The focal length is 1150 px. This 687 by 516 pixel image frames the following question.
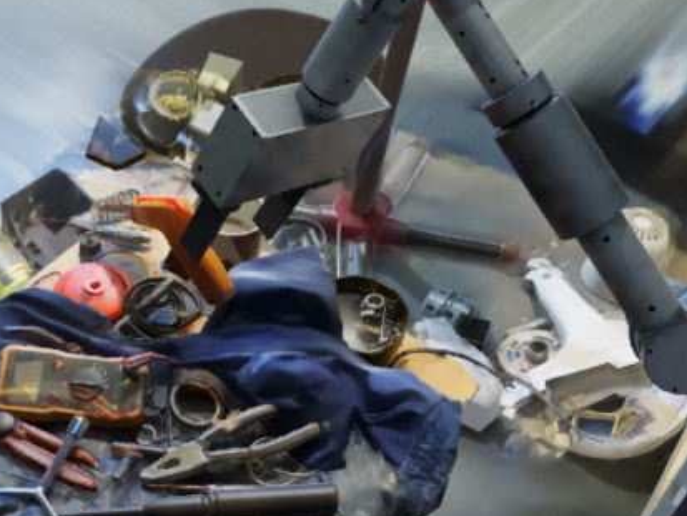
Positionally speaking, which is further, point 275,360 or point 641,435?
point 641,435

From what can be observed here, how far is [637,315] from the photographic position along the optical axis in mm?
875

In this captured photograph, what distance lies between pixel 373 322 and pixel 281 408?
17.6cm

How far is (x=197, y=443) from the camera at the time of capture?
1.158m

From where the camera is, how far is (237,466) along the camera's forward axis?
3.847ft

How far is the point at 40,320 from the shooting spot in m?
1.251

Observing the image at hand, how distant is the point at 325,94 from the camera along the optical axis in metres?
0.870

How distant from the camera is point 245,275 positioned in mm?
1249

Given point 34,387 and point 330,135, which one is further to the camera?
point 34,387

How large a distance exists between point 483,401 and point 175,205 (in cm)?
77.9

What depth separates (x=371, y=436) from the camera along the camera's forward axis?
1.215 metres

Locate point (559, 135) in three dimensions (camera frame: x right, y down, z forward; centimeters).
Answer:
(15.3, -8.7, 83.9)

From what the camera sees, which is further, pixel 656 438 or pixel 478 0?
pixel 656 438

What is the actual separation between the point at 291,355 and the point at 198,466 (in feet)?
0.518

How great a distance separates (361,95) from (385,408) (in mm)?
409

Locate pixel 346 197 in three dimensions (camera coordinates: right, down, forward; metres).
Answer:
(0.005, -0.110, 2.095)

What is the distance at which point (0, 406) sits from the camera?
1153 mm
